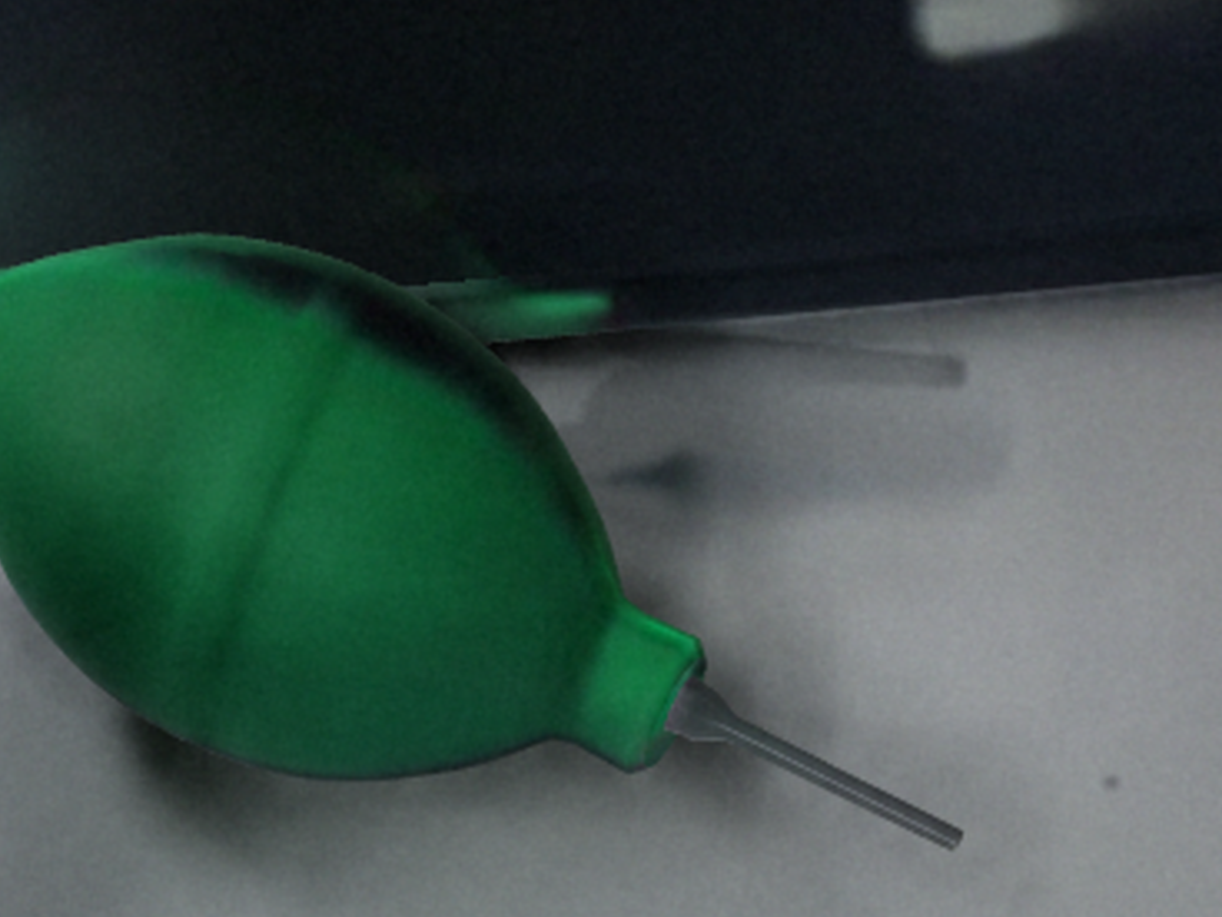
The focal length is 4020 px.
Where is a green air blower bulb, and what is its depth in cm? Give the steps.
Position in the image: (393, 566)
Edges: (219, 755), (550, 423)
Span in pixels = √((550 − 219)² + (755 − 423)²) = 469 px
Physical span ≈ 5.3 cm
Distance = focal length × physical span ÷ span in pixels = 4020 × 5.3 ÷ 469 = 45.4 cm
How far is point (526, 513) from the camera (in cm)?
44.2
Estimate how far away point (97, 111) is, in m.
0.52
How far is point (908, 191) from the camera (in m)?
0.49
